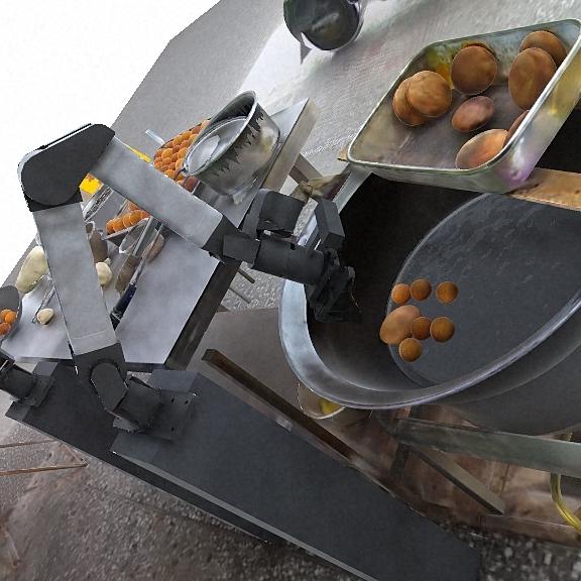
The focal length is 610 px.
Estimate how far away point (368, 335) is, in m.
1.07
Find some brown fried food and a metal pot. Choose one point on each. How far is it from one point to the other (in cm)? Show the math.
Brown fried food: at (425, 96), depth ~ 97.3 cm
Metal pot: at (219, 177), depth ~ 112.4 cm
Gap across the image ~ 36.5 cm
Depth gap = 112.4 - 97.3 = 15.1 cm
Straight-line distance = sqrt(gap across the image**2 + depth gap**2) = sqrt(36.5**2 + 15.1**2) = 39.5 cm
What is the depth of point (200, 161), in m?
1.10
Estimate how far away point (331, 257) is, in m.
0.92
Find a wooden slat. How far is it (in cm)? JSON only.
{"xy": [580, 191], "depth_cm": 70.5}
